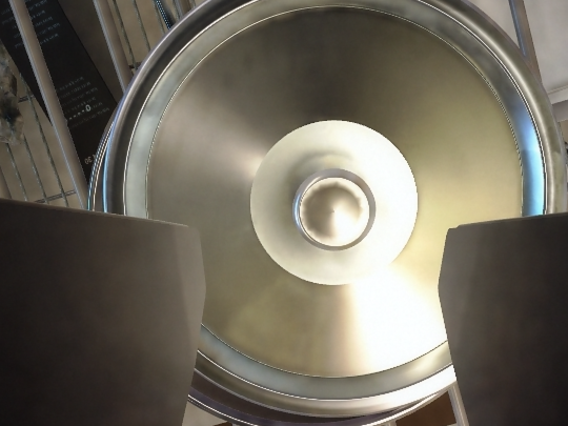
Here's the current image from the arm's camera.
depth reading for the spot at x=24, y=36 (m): 0.180
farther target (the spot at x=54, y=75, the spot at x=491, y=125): spot at x=54, y=75
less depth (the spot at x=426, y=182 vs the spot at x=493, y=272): spot at x=493, y=272
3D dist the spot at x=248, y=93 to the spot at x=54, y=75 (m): 0.547
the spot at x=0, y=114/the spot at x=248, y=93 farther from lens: spot at x=0, y=114
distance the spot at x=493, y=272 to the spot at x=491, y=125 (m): 0.084
